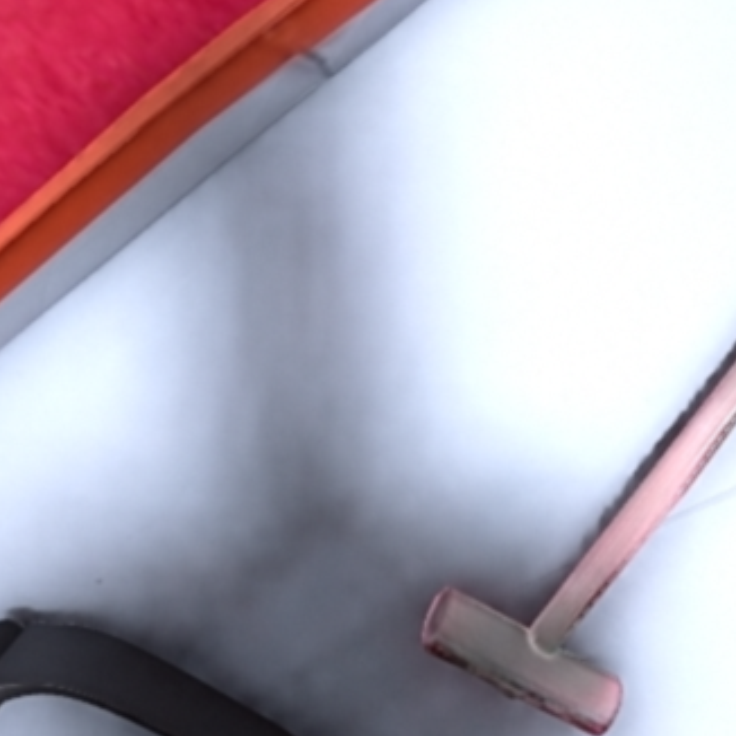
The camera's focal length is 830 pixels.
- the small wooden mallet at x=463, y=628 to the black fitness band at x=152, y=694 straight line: 5.7 cm
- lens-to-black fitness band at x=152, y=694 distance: 15.0 cm
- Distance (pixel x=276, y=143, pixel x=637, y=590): 10.5 cm
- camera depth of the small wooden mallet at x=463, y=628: 14.7 cm
